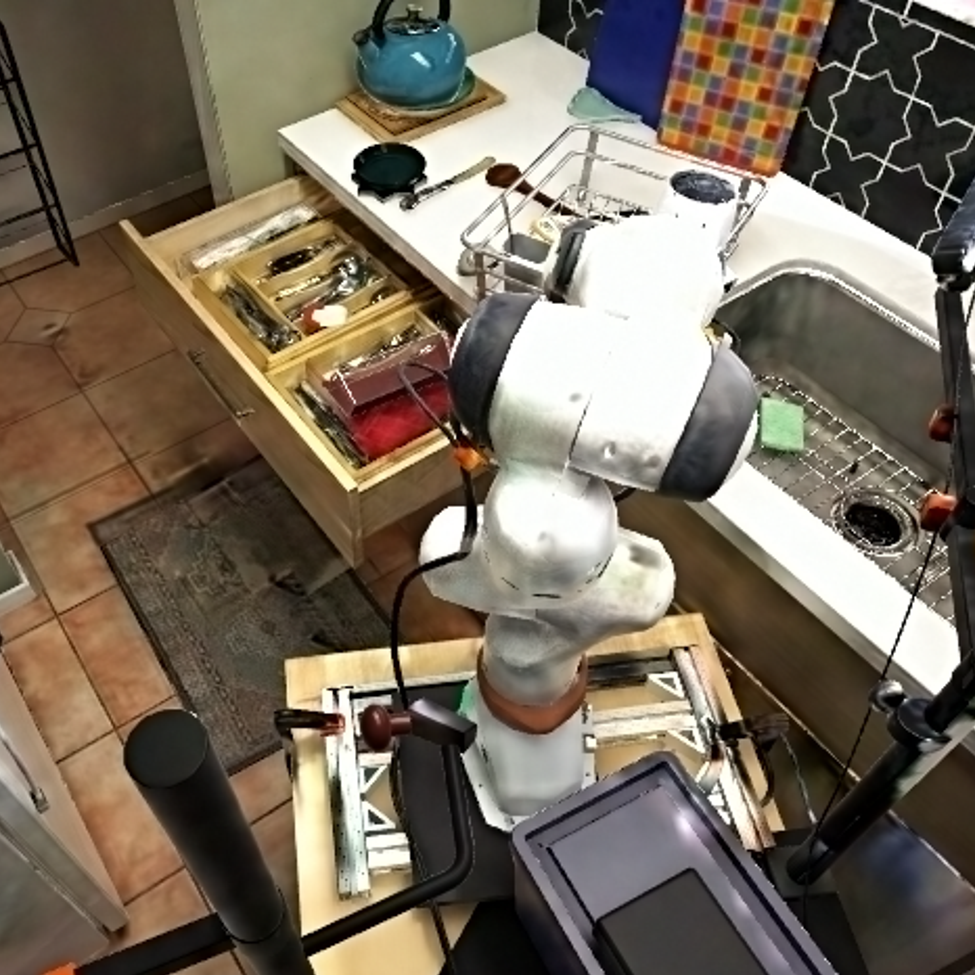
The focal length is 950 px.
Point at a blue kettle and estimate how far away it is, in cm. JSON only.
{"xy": [429, 67], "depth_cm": 173.0}
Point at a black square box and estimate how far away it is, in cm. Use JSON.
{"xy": [681, 953], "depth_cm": 83.9}
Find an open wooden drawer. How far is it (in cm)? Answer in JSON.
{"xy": [266, 429], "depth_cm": 156.0}
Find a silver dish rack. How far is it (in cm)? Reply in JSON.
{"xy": [586, 172], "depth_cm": 162.5}
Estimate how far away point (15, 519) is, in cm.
247.2
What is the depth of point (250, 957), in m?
0.576
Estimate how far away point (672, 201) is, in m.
0.993
